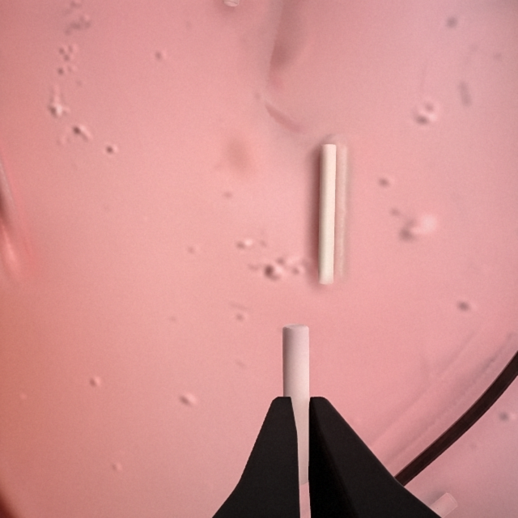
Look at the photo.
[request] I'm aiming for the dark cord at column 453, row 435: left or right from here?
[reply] right
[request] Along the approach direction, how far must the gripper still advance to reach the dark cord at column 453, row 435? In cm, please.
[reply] 4.9
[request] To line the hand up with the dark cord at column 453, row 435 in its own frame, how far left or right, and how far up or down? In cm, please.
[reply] right by 5.4, down by 5.1
